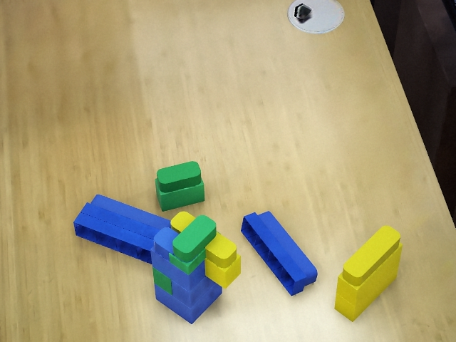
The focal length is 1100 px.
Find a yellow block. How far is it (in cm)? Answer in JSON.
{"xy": [372, 263], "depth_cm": 137.2}
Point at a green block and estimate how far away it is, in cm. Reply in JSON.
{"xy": [198, 239], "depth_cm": 132.9}
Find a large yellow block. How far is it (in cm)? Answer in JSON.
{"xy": [375, 292], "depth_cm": 143.4}
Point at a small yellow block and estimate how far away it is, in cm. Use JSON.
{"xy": [219, 267], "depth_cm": 134.9}
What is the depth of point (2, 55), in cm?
175.1
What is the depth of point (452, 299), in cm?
145.0
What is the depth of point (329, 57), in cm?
174.1
